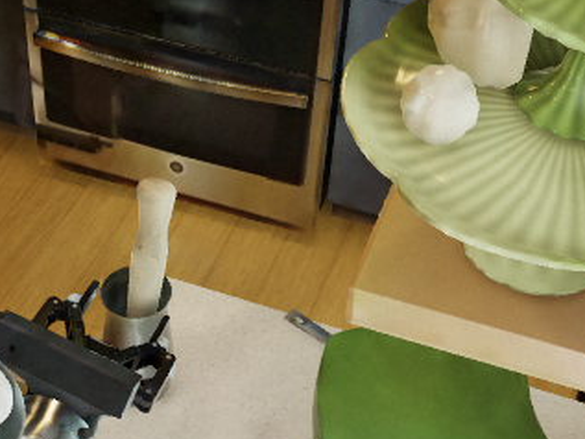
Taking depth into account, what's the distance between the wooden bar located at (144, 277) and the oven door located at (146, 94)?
4.9 ft

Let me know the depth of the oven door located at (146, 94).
8.9 ft

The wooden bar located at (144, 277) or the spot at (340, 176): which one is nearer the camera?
the wooden bar located at (144, 277)

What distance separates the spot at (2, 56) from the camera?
9.4 ft

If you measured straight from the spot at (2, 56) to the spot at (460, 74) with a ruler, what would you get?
7.6 ft

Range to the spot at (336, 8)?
7.9 ft

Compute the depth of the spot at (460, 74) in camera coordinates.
2.4 ft

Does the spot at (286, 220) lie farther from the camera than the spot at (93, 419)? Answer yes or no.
yes

